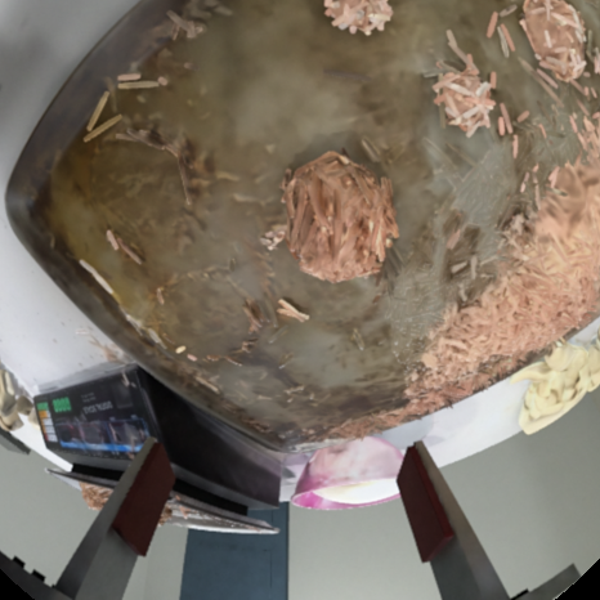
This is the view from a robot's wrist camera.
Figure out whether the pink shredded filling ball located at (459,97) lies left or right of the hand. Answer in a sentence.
To bring the tool in line with the pink shredded filling ball located at (459,97), nudge it right.

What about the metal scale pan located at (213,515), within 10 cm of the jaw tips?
no

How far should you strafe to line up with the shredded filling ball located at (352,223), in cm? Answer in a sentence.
The lateral shift required before the jaws line up with the shredded filling ball located at (352,223) is 3.2 cm right.

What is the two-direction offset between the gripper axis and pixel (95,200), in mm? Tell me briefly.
It's 132 mm left and 106 mm up.

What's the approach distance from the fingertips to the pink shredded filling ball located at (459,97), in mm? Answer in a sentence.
In the gripper's forward direction, the gap from the tips to the pink shredded filling ball located at (459,97) measures 62 mm.

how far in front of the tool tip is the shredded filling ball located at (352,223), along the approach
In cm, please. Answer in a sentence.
Along the gripper's pointing direction, the shredded filling ball located at (352,223) lies ahead of the fingertips by 6.9 cm.

